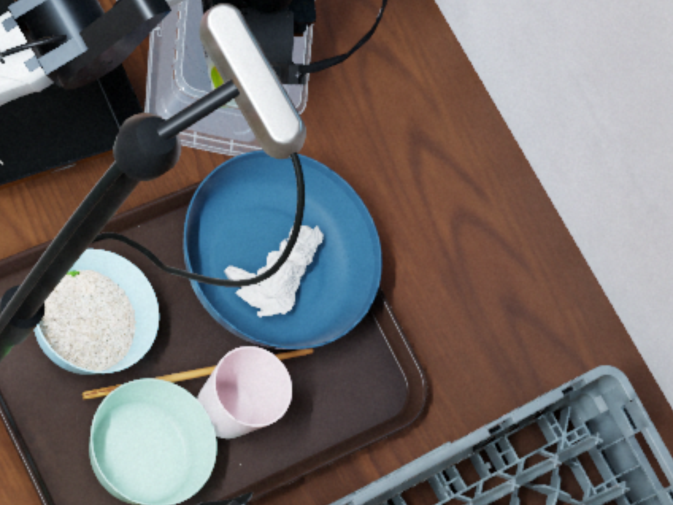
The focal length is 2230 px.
- pixel (235,205) camera range: 2.18 meters.
- camera depth of the light green bowl at (159,451): 2.06 meters.
- measured depth of the light blue bowl at (130,280): 2.08 meters.
